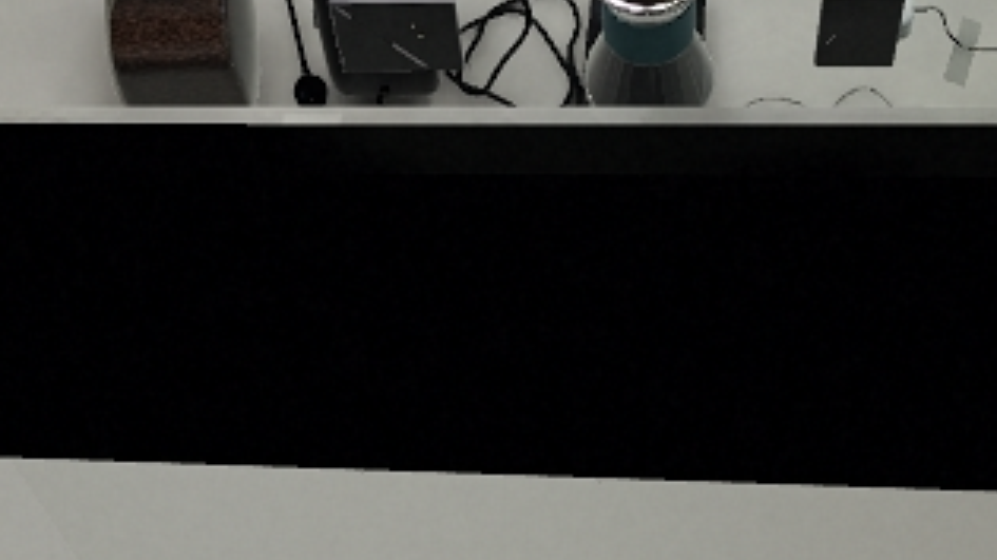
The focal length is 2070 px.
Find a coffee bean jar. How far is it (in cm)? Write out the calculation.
Pixel: (169, 33)
Opposite edges: (105, 22), (256, 22)
Size in the image = 256 - 105 = 151 px
Physical size: about 16.2 cm
Depth = focal length * physical size / size in the image = 2070 * 16.2 / 151 = 222.1 cm
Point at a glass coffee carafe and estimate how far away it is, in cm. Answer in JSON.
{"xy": [663, 52], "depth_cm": 199.2}
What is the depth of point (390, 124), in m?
2.07
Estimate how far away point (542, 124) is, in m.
2.04
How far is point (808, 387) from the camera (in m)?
2.50
